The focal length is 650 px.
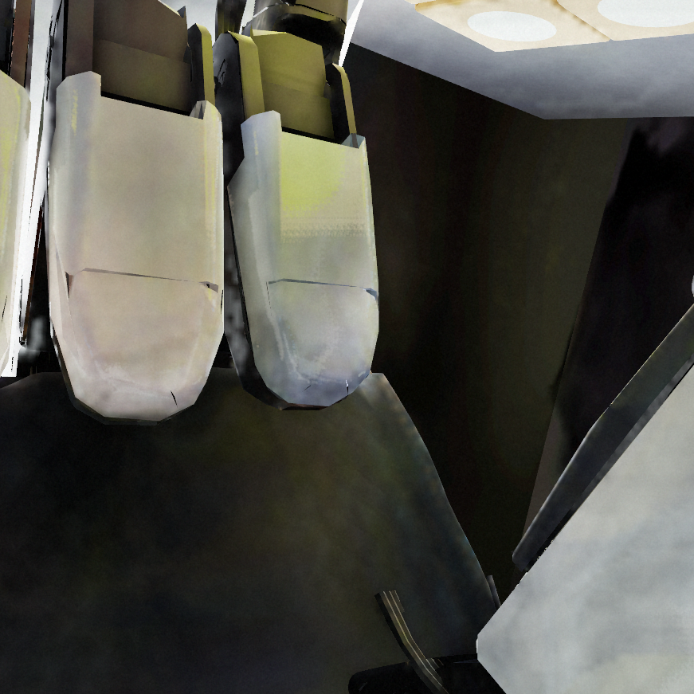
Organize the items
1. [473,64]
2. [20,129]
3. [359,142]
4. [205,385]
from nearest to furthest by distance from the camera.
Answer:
[20,129] → [359,142] → [205,385] → [473,64]

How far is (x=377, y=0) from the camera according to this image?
404mm

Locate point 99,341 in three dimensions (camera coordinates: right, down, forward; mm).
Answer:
(-21, 0, 56)

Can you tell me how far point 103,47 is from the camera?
0.07 metres

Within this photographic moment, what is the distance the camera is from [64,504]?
3.03 inches

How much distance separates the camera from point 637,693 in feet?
0.16

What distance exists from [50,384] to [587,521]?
72 millimetres

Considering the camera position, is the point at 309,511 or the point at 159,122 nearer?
the point at 159,122

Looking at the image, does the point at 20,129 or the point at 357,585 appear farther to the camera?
the point at 357,585

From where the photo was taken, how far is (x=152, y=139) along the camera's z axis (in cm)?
6.3

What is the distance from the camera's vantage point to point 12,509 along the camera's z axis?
0.07 meters

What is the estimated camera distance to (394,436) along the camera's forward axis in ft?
0.36

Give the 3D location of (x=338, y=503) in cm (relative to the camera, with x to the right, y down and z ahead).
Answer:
(-0.1, 2.2, 9.3)

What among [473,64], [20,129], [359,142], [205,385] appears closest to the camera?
[20,129]

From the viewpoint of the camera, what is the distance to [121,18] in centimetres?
7.4

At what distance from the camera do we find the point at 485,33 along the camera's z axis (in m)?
0.14

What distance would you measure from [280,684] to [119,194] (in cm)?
5.4

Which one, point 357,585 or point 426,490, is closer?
point 357,585

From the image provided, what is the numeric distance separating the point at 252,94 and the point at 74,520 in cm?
5.5

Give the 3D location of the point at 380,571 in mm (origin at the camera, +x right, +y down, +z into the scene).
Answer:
(4, 30, 86)

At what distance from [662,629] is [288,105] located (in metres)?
0.07

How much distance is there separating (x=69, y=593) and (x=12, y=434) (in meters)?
0.02
